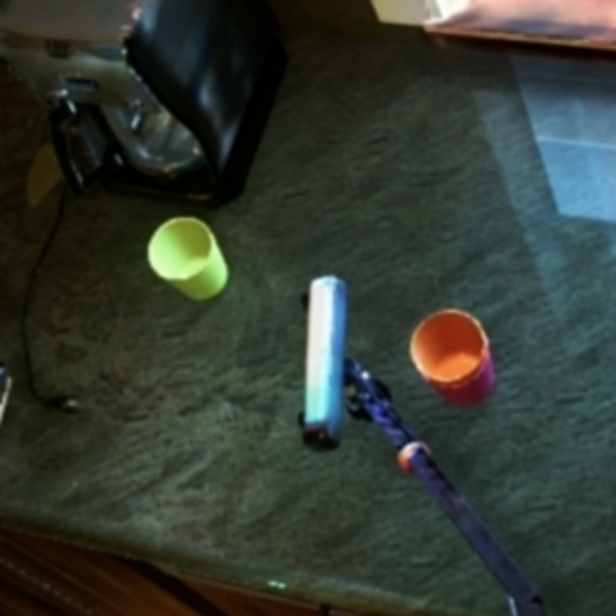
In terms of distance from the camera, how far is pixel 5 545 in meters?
2.160

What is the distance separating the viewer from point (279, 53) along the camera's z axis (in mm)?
1972

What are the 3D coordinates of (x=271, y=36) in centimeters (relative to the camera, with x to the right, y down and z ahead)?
(-4.3, -32.0, 196.1)

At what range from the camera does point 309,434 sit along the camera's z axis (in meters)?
1.559

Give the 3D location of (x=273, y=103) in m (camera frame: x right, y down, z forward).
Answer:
(-0.041, -0.243, 1.978)

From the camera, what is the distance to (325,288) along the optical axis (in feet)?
5.239

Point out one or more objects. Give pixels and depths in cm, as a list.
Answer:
- pink cup [476, 394]: 172.7 cm
- yellow-green cup [181, 262]: 191.2 cm
- orange cup [449, 348]: 176.1 cm

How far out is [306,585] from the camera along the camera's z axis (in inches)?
68.41

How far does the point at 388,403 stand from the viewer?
165.7cm

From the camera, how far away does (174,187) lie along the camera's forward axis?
1915 mm

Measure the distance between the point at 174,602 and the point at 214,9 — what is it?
0.810 meters

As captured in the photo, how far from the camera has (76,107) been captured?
1.880 m
